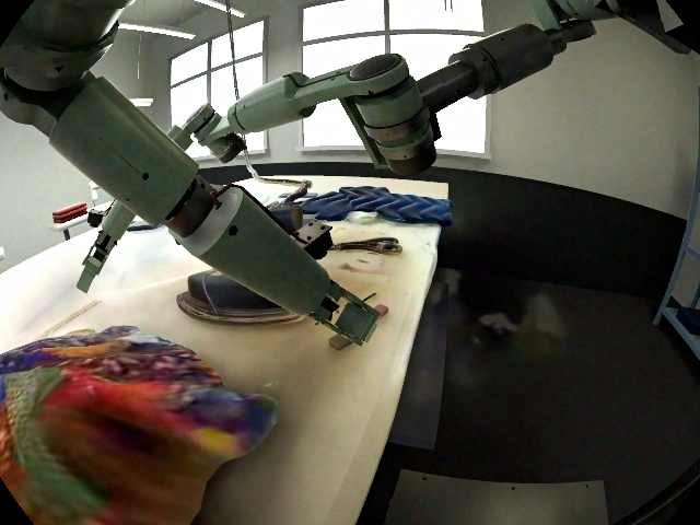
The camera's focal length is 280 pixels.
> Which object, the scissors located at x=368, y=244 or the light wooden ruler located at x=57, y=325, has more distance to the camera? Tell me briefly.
The farther one is the scissors.
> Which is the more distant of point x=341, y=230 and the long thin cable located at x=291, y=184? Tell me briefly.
Point x=341, y=230, I'd say.
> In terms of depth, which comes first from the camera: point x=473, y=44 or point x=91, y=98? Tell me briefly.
Point x=91, y=98 is closer to the camera.
